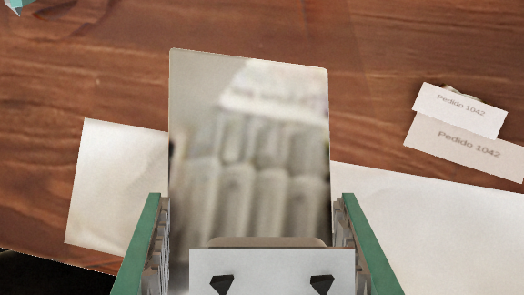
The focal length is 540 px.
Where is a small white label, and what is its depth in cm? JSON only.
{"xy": [458, 116], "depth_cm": 36.0}
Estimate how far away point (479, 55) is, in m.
0.362
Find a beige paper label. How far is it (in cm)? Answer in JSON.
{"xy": [466, 143], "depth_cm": 36.0}
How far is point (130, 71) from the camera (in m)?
0.423
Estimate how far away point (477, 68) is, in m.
0.362
